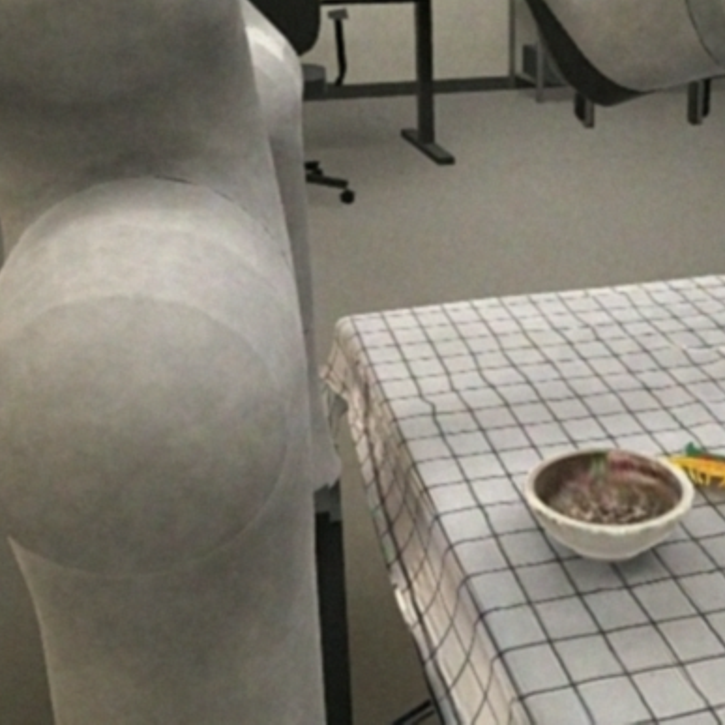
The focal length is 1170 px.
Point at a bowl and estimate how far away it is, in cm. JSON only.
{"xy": [566, 469], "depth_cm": 96.6}
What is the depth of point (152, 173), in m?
0.435
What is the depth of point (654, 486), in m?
0.958
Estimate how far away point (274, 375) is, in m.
0.354
